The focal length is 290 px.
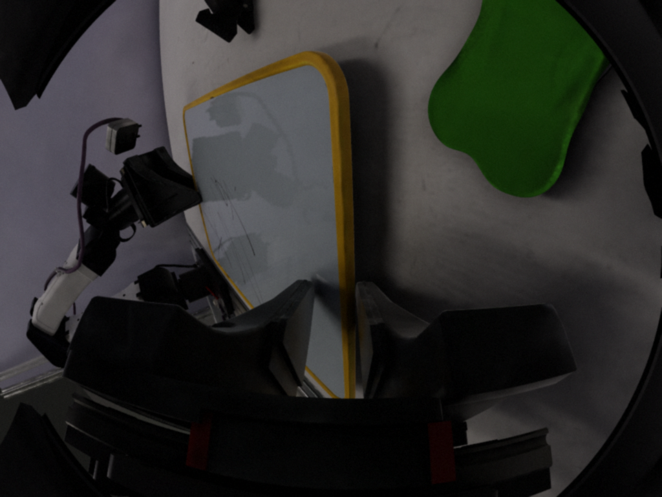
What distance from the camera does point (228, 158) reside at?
200mm

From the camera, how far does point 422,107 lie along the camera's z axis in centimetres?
8.9

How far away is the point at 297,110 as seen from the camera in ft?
0.367

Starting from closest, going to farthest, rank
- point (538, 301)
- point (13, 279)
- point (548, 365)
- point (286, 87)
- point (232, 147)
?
point (548, 365)
point (538, 301)
point (286, 87)
point (232, 147)
point (13, 279)

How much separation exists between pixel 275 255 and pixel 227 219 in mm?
97

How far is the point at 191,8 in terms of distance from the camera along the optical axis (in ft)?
0.833

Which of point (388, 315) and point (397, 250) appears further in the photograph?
point (397, 250)

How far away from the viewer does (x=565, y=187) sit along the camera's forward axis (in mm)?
60

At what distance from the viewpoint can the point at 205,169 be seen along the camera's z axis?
0.272 meters

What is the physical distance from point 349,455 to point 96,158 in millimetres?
833

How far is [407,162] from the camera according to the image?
4.10 inches

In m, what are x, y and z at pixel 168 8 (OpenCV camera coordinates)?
(-0.321, -0.474, 0.365)

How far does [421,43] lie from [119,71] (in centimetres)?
79.4

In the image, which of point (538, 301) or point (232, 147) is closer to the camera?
point (538, 301)

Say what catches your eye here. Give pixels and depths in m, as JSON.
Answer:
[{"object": "whiteboard", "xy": [252, 182], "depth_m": 0.176}]

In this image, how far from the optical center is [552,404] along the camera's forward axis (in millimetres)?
76

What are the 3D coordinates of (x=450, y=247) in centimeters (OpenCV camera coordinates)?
(4.4, 0.0, 10.1)

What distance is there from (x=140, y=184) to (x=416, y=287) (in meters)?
0.362
